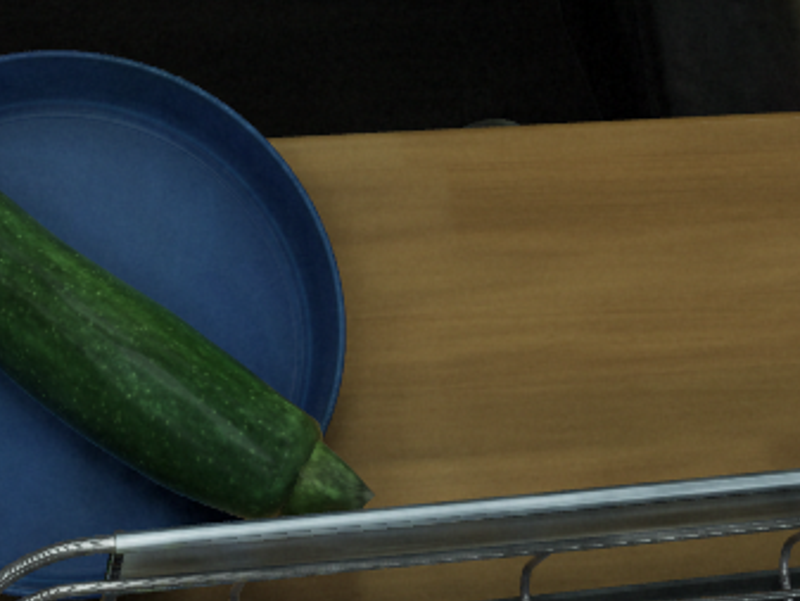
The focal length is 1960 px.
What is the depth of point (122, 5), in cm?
151.5
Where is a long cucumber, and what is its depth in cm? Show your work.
Position in the image: (183, 419)
Edges: (53, 415), (141, 292)
Span in the image = √((141 - 53)² + (415 - 292)²) = 151 px
Real span ≈ 4.8 cm
Distance = focal length × real span / span in the image = 1960 × 4.8 / 151 = 62.3 cm
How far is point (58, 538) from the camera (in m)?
0.635
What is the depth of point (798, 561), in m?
0.672
